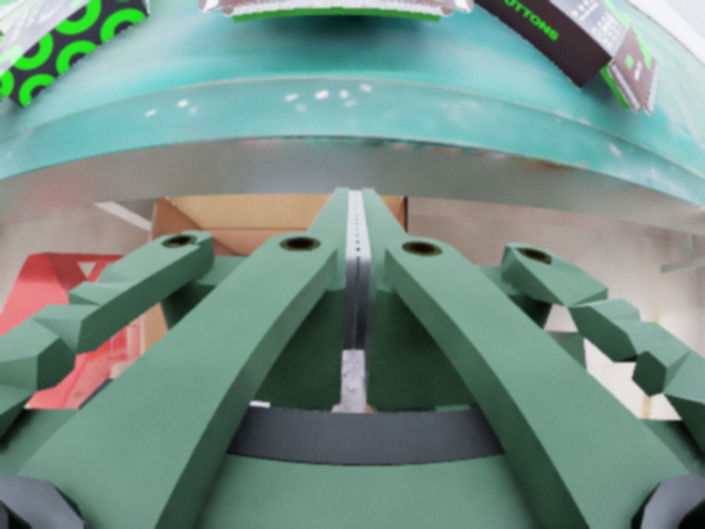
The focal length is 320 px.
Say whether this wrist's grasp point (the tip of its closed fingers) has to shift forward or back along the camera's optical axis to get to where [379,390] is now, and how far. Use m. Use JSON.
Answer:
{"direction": "back", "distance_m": 0.070}

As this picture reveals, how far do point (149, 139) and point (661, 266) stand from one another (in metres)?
1.931

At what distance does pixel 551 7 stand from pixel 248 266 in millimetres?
324

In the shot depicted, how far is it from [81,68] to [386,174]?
0.331 m

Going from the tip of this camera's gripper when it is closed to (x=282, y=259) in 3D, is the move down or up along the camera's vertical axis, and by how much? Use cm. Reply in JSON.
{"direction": "down", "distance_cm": 1.7}

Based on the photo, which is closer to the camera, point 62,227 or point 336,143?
point 336,143

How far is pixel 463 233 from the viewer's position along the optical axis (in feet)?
3.270

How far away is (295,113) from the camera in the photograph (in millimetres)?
188

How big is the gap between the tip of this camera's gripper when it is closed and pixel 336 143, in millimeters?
98

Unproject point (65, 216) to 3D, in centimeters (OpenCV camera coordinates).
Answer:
(-118.0, -19.5, 90.5)

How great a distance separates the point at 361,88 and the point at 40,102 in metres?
0.339

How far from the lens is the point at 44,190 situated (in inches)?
8.41

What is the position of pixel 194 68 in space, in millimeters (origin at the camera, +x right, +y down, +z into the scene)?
(-124, -155, 193)

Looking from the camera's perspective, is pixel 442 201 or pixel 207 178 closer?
pixel 207 178

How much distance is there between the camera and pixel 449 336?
0.095 feet

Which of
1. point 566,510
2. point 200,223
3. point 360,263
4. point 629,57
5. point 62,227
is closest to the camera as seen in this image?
point 566,510

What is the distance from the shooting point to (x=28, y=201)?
0.758ft

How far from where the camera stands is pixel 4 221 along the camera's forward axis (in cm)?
87.0

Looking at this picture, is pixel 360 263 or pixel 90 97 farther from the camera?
pixel 90 97

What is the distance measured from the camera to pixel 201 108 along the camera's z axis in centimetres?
18.5

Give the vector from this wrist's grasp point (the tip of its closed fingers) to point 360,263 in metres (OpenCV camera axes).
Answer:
(0.001, 0.017, -0.064)

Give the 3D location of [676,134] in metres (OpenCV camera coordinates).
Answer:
(0.436, -0.175, 0.234)

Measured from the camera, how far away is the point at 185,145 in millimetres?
184

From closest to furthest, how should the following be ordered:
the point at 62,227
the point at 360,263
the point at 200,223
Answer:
the point at 360,263 → the point at 200,223 → the point at 62,227

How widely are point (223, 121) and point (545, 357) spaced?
0.218 meters

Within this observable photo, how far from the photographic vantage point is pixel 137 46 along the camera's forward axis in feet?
0.640

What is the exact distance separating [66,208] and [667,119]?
1738 mm
